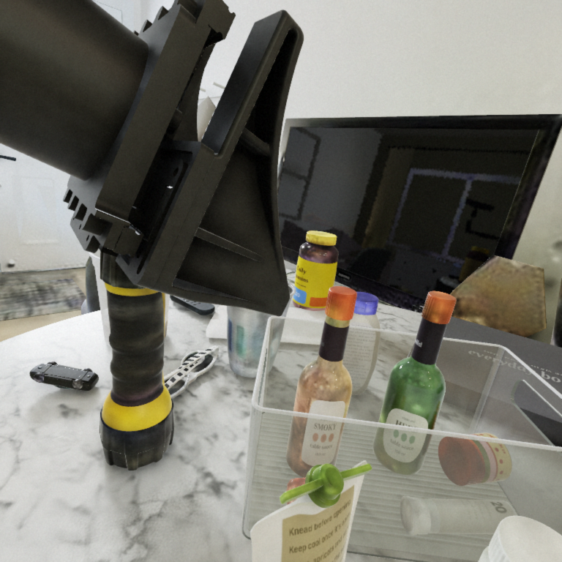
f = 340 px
What is the true 3D distance from the green sauce bottle at column 414, row 401 to the white framed sunglasses at column 175, row 385?
a. 28.0cm
b. 8.9cm
c. 49.7cm
d. 15.8cm
Answer:
a.
Can you tell how far the yellow capped jar at column 314, row 265 is from the camera?
a. 121.0cm
b. 37.2cm
c. 67.0cm
d. 218.2cm
Answer:
c.
How much distance separates the camera from the white framed sunglasses at column 175, row 385?
a. 42.8cm
b. 20.3cm
Answer:
a.
Please report the distance between the lens and pixel column 327, row 195.
a. 242.5cm
b. 70.4cm
c. 37.9cm
d. 130.6cm
Answer:
d.
Pixel column 293, row 31 nearer to the lens than the red capped bottle at column 317, row 396?
a. No
b. Yes
Answer:
b.
Pixel column 185, row 541 and the green sauce bottle at column 414, row 401: which of them is farther from the lens?
a. pixel column 185, row 541
b. the green sauce bottle at column 414, row 401
Answer:
b.
Determine whether pixel column 233, row 192 is located at a distance greater than 6cm from the camera.
a. Yes
b. No
Answer:
a.
Next: pixel column 314, row 296 or pixel column 29, row 550, which is closer to the camera?
a. pixel column 314, row 296
b. pixel column 29, row 550
Answer:
b.
